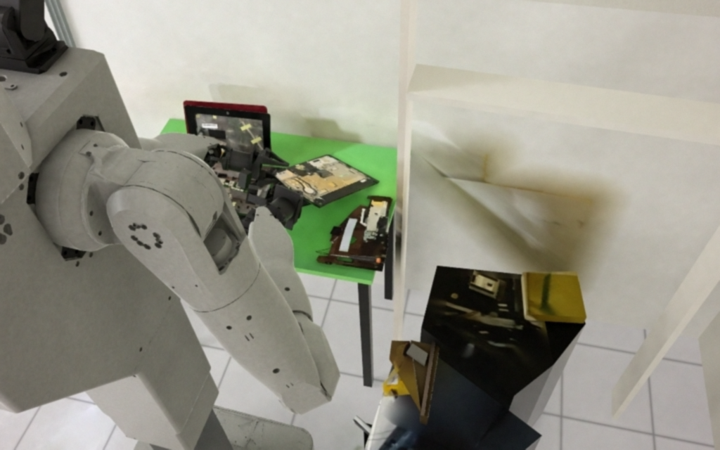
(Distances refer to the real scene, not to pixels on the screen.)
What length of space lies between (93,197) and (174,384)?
54.1 centimetres

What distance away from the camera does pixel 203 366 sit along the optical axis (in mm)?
1267

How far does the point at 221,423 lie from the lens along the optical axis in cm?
178.4

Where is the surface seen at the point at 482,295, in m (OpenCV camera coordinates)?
(0.336, 0.194, 1.654)

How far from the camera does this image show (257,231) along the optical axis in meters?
1.270

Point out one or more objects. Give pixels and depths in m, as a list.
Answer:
- brown laptop bottom cover (365, 231): 1.594 m
- yellow carton (557, 303): 1.595 m

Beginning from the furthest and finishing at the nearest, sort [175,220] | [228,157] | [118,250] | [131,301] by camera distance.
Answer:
[228,157] > [131,301] > [118,250] > [175,220]

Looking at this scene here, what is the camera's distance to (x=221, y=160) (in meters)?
1.586

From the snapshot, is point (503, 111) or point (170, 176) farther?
point (503, 111)

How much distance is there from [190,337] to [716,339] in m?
1.774

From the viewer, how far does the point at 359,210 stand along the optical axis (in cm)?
164.7

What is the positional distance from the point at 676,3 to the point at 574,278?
71.9cm

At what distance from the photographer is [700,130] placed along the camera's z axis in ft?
3.719

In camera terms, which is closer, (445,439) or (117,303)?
(117,303)

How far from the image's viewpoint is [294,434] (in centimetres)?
175.6

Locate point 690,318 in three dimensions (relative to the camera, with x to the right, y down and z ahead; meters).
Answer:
(0.833, 0.235, 1.523)

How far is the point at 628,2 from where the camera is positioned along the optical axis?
1341 mm

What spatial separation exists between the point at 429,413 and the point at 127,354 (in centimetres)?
82.3
